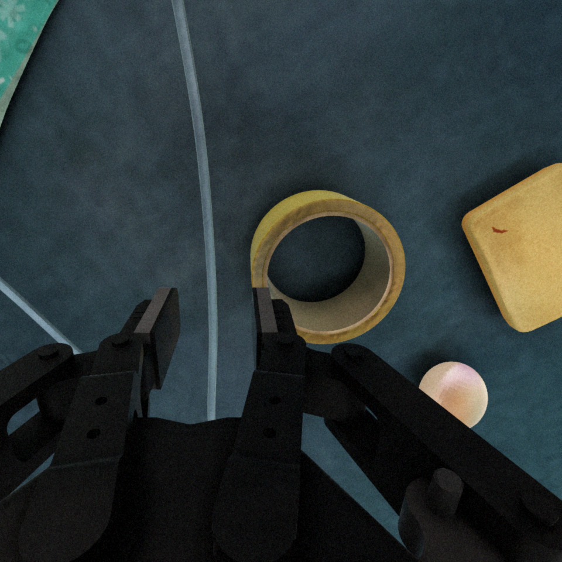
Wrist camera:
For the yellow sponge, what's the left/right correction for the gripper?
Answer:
Right by 214 mm
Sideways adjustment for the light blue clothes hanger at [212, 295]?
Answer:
Left by 3 mm
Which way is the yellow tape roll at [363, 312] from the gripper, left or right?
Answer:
Right
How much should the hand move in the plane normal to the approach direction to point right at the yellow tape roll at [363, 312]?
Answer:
Right by 97 mm, down by 52 mm
